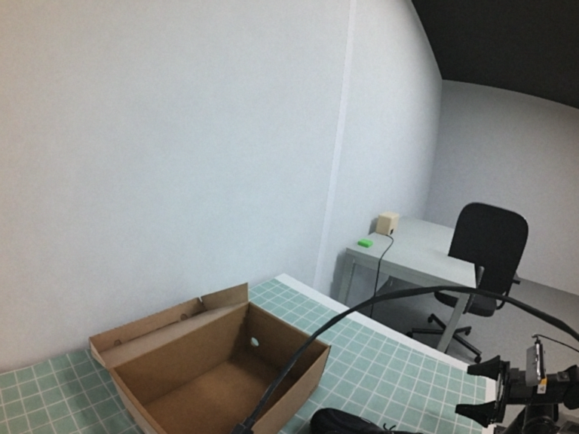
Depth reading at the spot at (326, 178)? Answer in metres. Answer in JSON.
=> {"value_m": 1.133}
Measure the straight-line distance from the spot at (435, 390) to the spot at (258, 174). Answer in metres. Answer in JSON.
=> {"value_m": 0.758}
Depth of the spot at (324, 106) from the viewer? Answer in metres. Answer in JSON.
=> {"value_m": 0.988}
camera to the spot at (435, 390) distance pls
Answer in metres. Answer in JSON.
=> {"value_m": 0.456}
